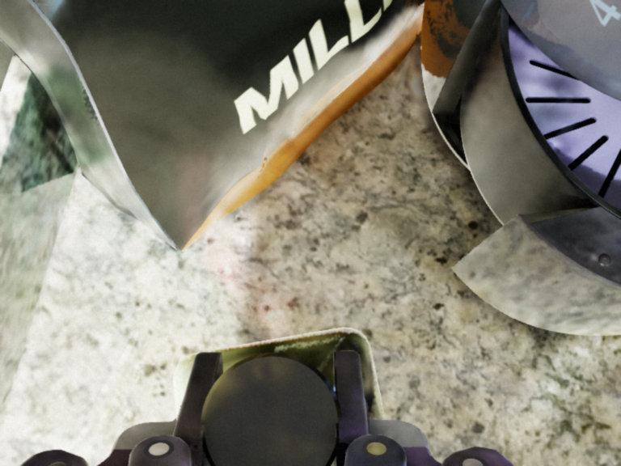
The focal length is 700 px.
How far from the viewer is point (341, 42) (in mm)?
394

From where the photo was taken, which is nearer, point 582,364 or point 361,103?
point 582,364

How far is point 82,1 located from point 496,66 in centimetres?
21.3

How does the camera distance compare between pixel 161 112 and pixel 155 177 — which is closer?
pixel 161 112

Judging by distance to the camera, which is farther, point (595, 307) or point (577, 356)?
point (577, 356)

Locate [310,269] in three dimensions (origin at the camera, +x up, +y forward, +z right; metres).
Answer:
(-0.025, 0.478, 0.000)

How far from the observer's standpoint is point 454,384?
0.456 m

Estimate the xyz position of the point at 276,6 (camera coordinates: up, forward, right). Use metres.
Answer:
(0.110, 0.341, -0.016)

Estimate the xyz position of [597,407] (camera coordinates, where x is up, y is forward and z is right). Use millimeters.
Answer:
(-113, 452, 186)

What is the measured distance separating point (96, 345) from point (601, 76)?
34.2 centimetres

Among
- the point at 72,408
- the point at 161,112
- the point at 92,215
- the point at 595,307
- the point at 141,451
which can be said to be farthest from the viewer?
the point at 92,215

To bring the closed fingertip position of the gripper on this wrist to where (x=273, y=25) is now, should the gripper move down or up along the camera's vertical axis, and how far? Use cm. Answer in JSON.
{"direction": "up", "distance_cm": 14.3}

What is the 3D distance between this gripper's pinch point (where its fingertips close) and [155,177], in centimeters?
21.1

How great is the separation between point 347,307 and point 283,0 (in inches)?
8.34

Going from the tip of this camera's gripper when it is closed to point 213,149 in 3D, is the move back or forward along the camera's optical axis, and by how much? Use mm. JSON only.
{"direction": "forward", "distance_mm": 190}

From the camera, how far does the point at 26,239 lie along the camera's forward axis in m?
0.434

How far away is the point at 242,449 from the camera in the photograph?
0.486 ft

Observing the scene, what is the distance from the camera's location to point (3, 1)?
0.307 meters

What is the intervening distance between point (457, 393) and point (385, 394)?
47 mm

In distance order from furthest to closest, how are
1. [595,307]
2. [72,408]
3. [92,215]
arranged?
[92,215] → [72,408] → [595,307]

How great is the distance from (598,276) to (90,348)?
1.040ft

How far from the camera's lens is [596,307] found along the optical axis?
1.159 ft

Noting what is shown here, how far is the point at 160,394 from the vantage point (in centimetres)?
45.2

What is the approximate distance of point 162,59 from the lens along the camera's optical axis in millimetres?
304

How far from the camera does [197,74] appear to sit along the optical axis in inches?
12.85

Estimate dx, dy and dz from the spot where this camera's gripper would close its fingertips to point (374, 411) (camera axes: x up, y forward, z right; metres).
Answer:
(-0.018, 0.043, 0.030)

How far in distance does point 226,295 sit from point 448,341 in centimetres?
15.2
